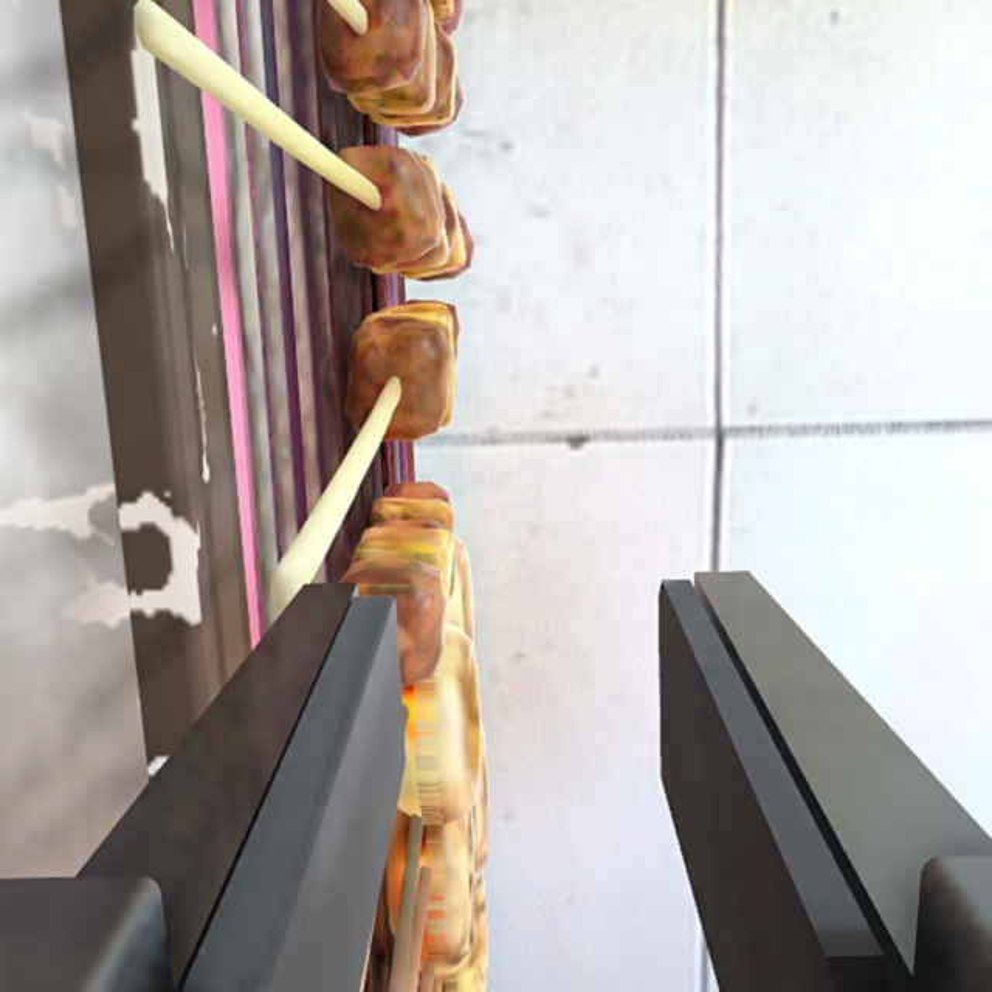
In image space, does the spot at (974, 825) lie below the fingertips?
Yes.
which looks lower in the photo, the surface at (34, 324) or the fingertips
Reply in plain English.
The fingertips are lower in the photo.
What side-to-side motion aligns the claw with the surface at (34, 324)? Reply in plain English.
Looks like 0.063 meters to the left.
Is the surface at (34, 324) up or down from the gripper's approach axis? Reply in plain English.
For pointing at the surface at (34, 324), the required vertical shift in gripper coordinates is up.
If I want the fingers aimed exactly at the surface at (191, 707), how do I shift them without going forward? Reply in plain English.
You'd go 0.049 meters to the left and 0.035 meters down.
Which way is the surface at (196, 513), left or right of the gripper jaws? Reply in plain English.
Left, I think.
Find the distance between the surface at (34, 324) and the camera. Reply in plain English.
It's roughly 0.133 meters from the lens.
